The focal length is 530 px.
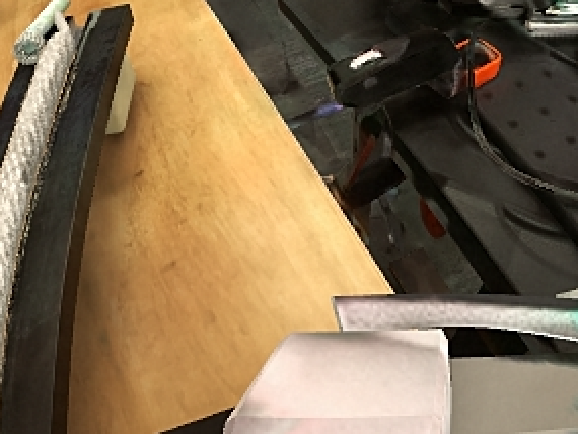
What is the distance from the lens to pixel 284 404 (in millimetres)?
83

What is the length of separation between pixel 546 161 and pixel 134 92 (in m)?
0.267

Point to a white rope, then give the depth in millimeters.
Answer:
[1, 254], 203 millimeters

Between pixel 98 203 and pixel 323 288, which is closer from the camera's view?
pixel 323 288

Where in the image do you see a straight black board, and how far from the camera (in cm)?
(25, 372), 18.8 cm

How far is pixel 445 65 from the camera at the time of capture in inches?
11.02

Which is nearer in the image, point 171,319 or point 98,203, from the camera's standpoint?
point 171,319

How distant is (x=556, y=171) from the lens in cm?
25.9

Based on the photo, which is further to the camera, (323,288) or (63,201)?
(323,288)

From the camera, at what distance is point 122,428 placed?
0.753ft

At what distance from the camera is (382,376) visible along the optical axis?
90 millimetres

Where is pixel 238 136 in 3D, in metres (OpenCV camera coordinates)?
(-0.031, -0.049, 0.316)

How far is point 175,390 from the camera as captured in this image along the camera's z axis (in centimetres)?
23.8

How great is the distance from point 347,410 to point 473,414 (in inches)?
0.96

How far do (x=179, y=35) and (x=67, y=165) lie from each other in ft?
0.581

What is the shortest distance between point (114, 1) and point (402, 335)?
0.417 m

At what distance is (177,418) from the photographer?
23.0 cm

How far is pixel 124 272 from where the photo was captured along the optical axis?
27.4cm

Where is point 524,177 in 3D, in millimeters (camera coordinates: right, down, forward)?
(112, -20, 234)
